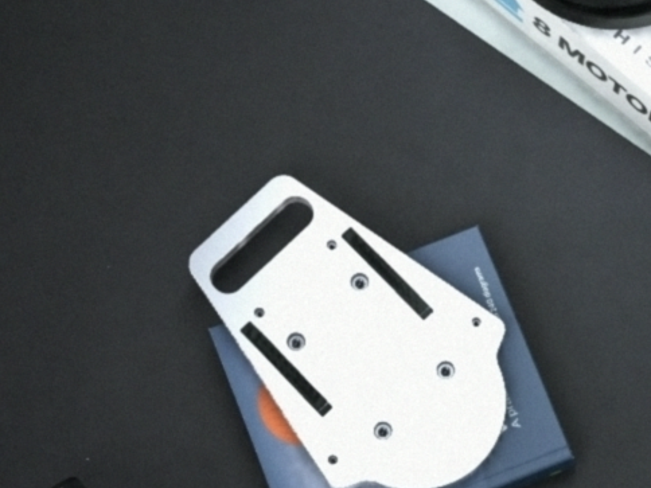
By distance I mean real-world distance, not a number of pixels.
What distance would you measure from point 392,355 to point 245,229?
0.520ft

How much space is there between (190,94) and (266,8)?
0.328 ft

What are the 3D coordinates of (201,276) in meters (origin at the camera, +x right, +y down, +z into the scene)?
(-0.100, 0.026, 2.046)

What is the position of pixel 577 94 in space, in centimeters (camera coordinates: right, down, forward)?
(21.6, -12.8, 216.3)

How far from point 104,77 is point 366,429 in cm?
39.3

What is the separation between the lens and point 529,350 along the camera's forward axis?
2.039 m

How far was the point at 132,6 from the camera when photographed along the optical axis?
2.172 metres

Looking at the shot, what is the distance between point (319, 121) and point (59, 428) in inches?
13.21

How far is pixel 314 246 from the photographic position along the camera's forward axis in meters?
2.047

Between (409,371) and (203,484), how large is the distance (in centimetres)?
19.8

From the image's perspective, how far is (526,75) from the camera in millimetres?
2141

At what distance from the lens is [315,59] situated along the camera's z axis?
215.3cm

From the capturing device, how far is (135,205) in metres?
2.129

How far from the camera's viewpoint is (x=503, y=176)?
2121mm

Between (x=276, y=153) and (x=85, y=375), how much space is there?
245 mm

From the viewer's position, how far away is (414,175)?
6.970ft

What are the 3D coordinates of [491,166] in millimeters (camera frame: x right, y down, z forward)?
(140, -66, 2123)

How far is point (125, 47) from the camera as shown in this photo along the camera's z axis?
7.097 feet
